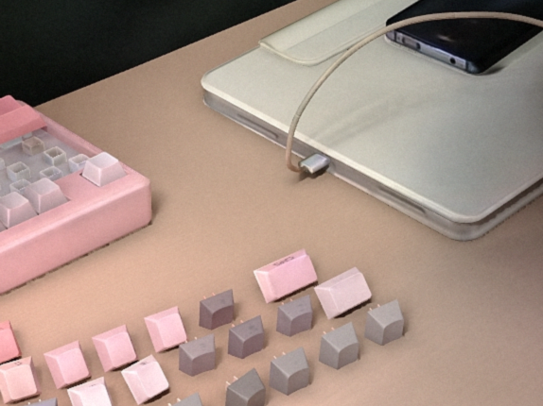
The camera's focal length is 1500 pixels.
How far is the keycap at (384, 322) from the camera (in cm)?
76.9
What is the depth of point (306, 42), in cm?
95.5
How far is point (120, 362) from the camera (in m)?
0.73
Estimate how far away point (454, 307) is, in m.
0.78
